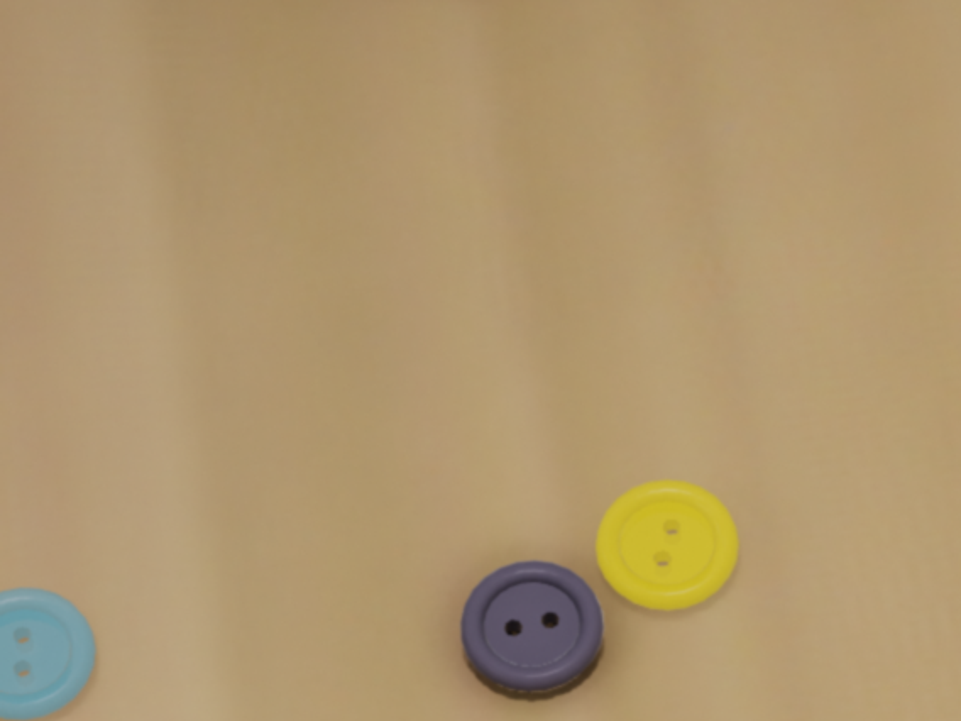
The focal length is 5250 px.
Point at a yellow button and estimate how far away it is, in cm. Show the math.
Position in the image: (708, 547)
Opposite edges: (619, 593), (715, 496)
Size in the image = sqrt((715 - 619)**2 + (593 - 496)**2) = 136 px
Actual size ~ 1.1 cm
Depth = focal length * actual size / size in the image = 5250 * 1.1 / 136 = 42.5 cm
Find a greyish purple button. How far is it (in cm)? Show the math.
Position in the image: (494, 615)
Opposite edges: (460, 626), (604, 626)
Size in the image = 604 - 460 = 144 px
Actual size ~ 1.1 cm
Depth = focal length * actual size / size in the image = 5250 * 1.1 / 144 = 40.1 cm
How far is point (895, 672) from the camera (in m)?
0.42
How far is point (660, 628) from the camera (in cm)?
42.2
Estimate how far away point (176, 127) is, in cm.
44.4
